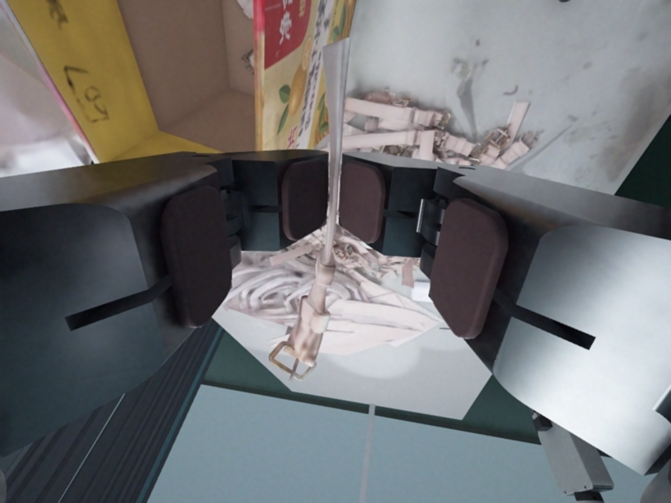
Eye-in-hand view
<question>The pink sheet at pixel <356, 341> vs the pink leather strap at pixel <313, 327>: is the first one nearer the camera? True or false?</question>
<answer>False</answer>
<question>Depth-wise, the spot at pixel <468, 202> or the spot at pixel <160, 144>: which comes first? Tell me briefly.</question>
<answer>Should be the spot at pixel <468, 202>.</answer>
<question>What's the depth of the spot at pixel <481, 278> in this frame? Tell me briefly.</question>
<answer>Approximately 5.6 cm.</answer>
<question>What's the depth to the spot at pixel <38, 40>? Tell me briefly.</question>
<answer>Around 22.2 cm.</answer>
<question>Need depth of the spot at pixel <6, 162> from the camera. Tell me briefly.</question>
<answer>Approximately 50.4 cm.</answer>
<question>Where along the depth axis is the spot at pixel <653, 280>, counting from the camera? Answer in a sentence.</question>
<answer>Its depth is about 3.8 cm.</answer>
